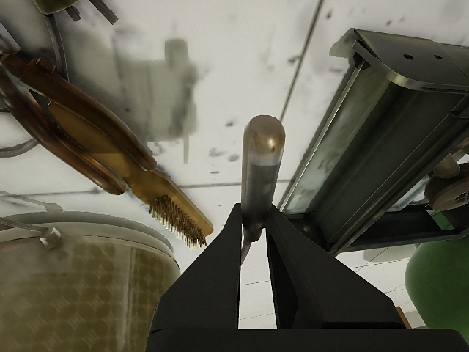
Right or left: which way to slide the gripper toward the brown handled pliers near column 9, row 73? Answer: left
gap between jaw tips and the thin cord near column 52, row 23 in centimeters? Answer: 16
